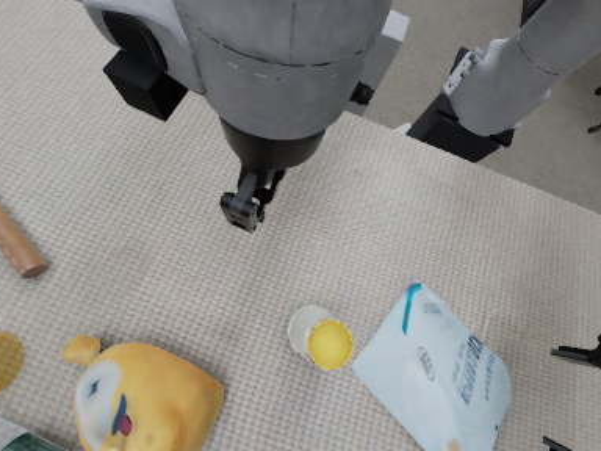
### In this picture, how far from the camera is the light blue packet at pixel (446, 398)? (Unit: inches)
About 14.3 in

### In this picture, how far from the camera is the yellow plush toy at pixel (151, 406)? (Unit: inches)
About 9.9 in

### In this picture, how far from the camera is the spot at (88, 2)? (Unit: inches)
About 4.3 in

### In this picture, how far from the camera is the spot at (190, 68)? (Unit: inches)
About 4.2 in

